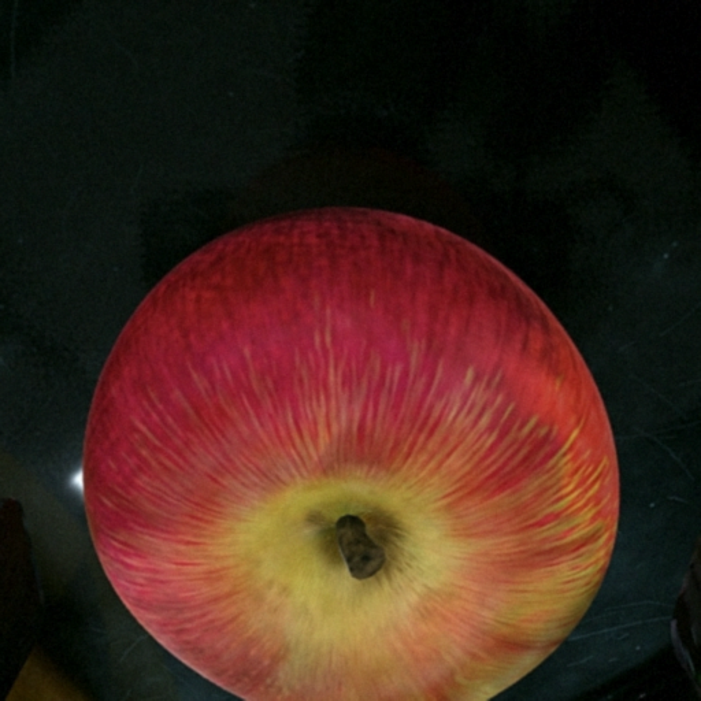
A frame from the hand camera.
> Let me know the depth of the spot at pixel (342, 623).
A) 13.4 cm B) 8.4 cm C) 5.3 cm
B
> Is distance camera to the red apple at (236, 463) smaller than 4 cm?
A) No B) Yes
A
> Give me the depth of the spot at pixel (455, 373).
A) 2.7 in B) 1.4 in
A
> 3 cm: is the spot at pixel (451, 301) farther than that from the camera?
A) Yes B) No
A
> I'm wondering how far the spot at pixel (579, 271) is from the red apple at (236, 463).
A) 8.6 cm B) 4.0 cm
A
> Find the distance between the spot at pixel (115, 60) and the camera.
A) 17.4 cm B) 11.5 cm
B
